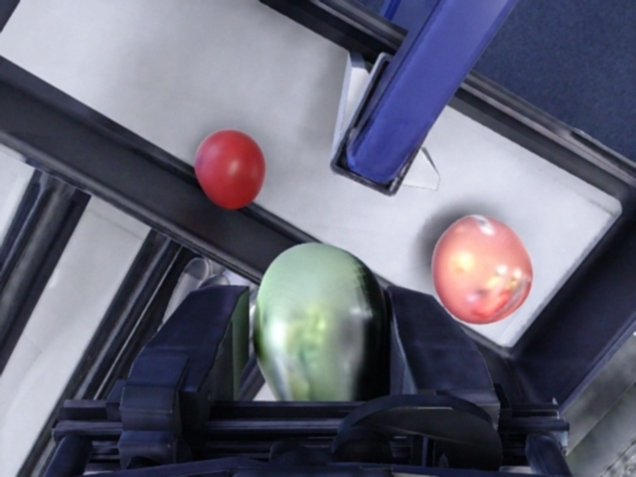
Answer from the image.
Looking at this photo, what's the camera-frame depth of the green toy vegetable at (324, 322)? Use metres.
Around 0.153 m.
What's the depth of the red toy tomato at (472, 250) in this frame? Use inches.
It's 10.8 in away.
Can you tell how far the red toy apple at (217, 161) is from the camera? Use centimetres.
Estimated at 26.6 cm.
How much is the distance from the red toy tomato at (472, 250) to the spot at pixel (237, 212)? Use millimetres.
Roughly 103 mm.
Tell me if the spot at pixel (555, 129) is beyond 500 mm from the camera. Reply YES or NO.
NO
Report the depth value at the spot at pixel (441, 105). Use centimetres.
Maybe 21.7 cm.
